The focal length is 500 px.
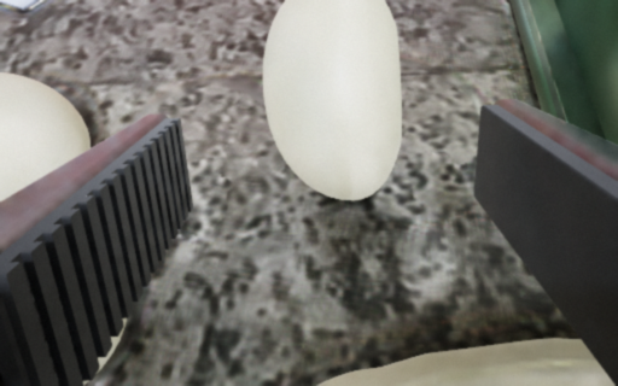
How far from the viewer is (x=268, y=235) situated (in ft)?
0.523

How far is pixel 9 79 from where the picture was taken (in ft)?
0.512

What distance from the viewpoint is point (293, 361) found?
136 mm

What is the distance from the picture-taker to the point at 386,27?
5.06 inches

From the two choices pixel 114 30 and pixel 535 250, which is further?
pixel 114 30

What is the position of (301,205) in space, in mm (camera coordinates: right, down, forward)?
(-3, 4, 166)

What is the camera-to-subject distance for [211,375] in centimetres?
13.5

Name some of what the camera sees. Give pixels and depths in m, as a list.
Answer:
- dough ball [325, 76]: 0.120 m

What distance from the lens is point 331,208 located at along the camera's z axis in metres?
0.164

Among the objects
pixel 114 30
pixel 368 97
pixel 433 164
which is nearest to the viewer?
pixel 368 97

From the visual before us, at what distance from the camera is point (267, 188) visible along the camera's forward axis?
17.1 centimetres

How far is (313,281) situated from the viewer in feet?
0.490

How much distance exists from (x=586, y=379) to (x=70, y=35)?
9.30 inches

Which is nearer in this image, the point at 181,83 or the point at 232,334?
the point at 232,334

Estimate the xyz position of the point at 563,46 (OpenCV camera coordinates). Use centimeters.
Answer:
(9.7, -5.6, 19.1)

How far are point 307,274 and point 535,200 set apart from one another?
0.282 ft

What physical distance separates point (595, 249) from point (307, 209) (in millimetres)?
111

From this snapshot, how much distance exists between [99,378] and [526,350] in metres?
0.110
